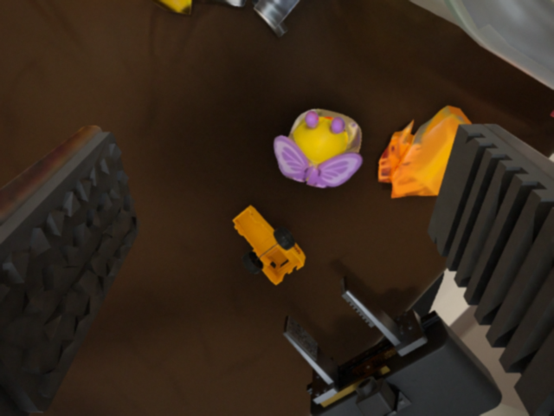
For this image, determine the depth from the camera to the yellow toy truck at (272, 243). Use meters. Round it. 0.31 meters.
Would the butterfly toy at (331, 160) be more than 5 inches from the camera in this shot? yes
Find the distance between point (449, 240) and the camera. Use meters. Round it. The camera is 0.07 meters from point (449, 240).
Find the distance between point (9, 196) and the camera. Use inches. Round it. Somewhere near 2 inches.
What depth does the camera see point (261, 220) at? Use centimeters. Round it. The camera is 30 centimeters from point (261, 220).
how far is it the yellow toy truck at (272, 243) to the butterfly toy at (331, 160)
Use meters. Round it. ~0.10 meters
